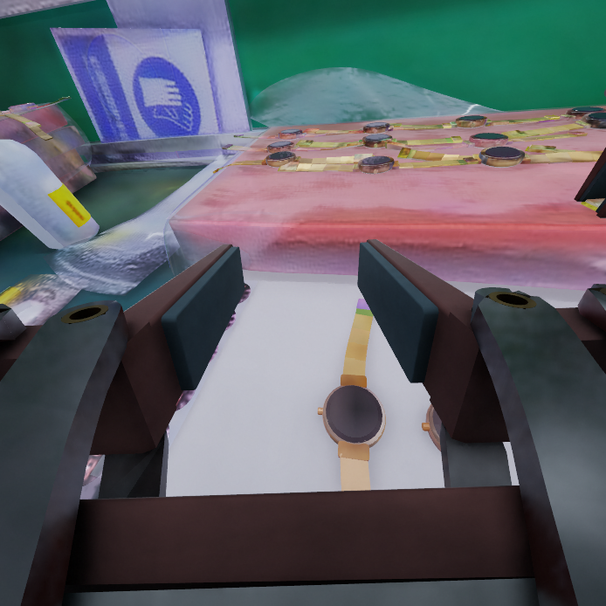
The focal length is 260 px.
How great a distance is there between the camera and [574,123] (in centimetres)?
30.6

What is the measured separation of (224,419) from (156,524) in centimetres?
17.3

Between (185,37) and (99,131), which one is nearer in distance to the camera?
(185,37)

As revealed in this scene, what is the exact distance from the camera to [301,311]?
0.235 metres

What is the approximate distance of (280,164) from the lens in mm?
309

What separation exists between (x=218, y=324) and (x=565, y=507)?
0.240ft

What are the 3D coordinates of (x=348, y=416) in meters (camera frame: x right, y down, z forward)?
(0.028, 0.069, 0.160)

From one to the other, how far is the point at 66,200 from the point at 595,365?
1.606 feet

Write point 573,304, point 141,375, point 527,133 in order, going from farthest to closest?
point 527,133 > point 573,304 > point 141,375

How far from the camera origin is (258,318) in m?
0.235

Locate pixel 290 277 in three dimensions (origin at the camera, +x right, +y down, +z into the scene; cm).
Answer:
(-1.4, -2.8, 26.9)

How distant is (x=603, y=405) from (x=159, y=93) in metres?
0.687

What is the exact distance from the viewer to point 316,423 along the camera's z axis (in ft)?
0.554

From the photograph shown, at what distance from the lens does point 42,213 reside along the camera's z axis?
1.054 ft

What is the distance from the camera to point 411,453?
0.499 ft

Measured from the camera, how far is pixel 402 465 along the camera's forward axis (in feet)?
0.488

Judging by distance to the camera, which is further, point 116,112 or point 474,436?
point 116,112
